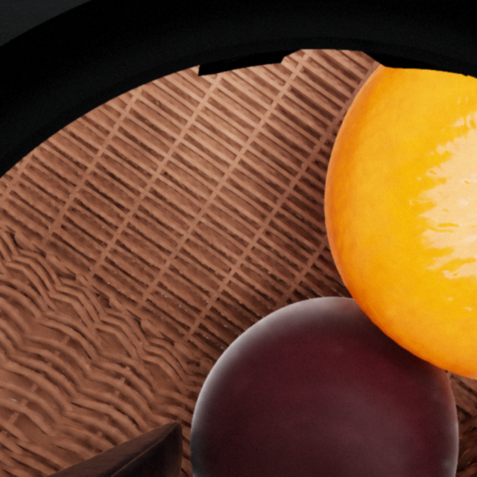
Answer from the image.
> Please say distance from gripper finger tip until the spot at (332, 96).
9.2cm
> Please say distance from gripper finger tip until the spot at (314, 194).
6.9cm
